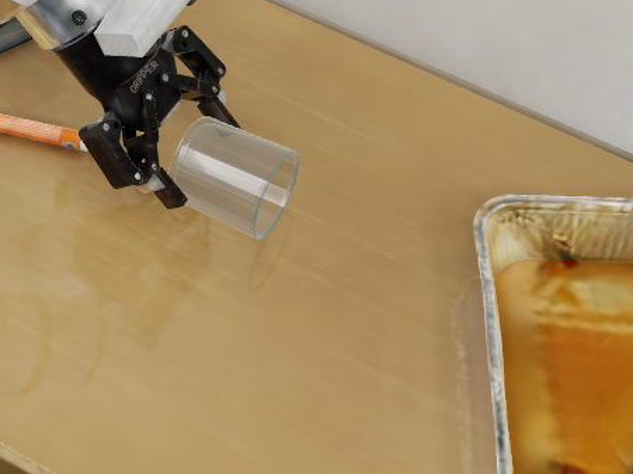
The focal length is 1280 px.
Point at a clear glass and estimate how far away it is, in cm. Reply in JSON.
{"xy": [247, 195], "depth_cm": 105.4}
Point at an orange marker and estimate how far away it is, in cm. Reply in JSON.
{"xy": [59, 135], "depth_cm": 114.1}
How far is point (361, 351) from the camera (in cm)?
104.6
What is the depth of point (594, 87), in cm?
121.2
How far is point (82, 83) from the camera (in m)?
1.037
